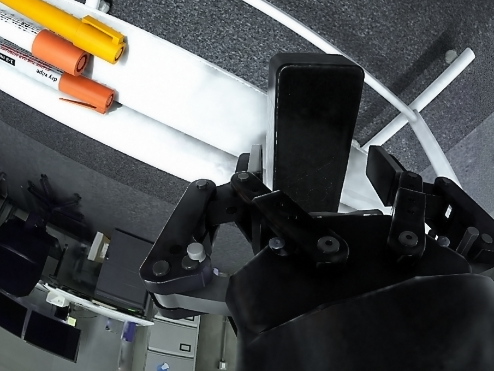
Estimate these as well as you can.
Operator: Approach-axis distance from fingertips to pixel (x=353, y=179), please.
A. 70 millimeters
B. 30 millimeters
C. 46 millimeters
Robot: C. 46 millimeters
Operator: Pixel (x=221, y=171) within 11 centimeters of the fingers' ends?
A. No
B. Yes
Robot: B. Yes
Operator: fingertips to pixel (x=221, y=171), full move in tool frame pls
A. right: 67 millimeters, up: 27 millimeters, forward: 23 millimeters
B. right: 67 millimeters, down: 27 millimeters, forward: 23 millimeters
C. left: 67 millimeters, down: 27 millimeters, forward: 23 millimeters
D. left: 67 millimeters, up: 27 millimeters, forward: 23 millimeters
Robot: C. left: 67 millimeters, down: 27 millimeters, forward: 23 millimeters
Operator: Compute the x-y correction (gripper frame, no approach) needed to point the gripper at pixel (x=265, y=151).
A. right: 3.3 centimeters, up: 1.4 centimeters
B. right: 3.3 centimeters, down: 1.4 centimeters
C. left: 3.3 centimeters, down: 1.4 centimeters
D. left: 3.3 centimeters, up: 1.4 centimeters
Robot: C. left: 3.3 centimeters, down: 1.4 centimeters
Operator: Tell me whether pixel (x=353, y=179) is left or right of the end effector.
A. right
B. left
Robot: A. right
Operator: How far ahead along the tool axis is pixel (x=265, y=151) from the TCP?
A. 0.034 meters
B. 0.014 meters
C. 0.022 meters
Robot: A. 0.034 meters
